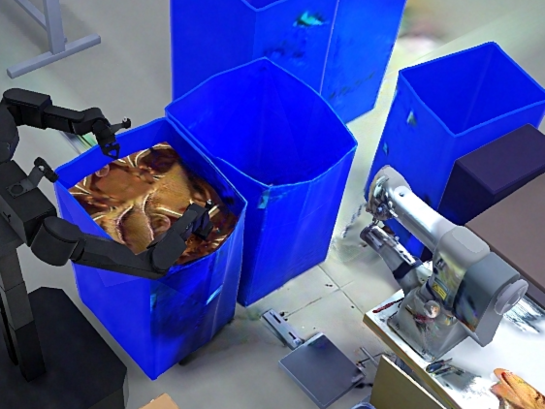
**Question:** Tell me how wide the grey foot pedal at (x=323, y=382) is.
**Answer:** About 0.29 m

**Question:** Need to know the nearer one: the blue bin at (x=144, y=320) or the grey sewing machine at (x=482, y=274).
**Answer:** The grey sewing machine

